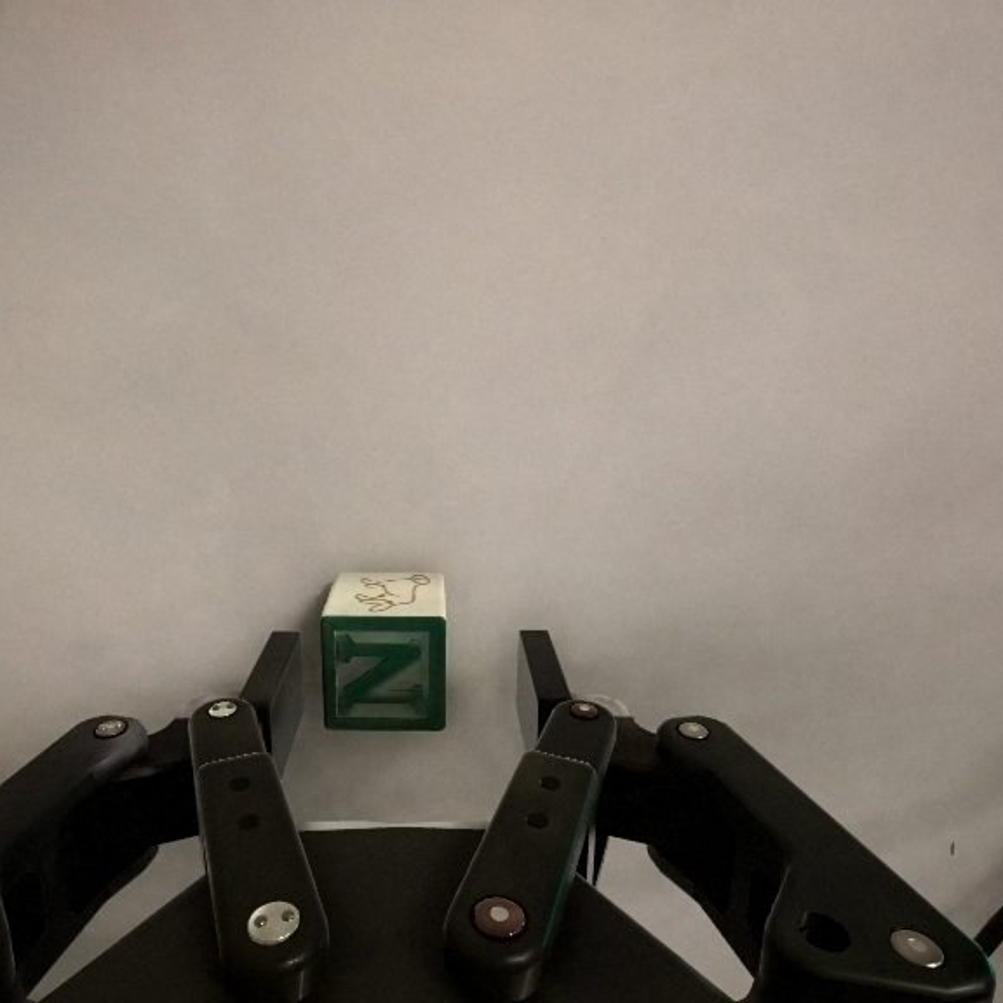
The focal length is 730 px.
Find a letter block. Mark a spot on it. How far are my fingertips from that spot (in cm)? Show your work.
Where the fingertips would meet: pixel (411, 661), depth ~ 18.6 cm
Letter block: pixel (401, 664), depth ~ 17.1 cm
Forward = object depth - fingertip depth = 17.1 - 18.6 = -1.5 cm
Right of the fingertips ~ -0.2 cm
Down from the fingertips ~ -0.2 cm
Distance = sqrt(forward**2 + right**2 + down**2) = sqrt((-1.5)**2 + (-0.2)**2 + (-0.2)**2) = 1.5 cm
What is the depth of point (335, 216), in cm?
17.7
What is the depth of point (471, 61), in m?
0.169
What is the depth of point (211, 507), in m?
0.195
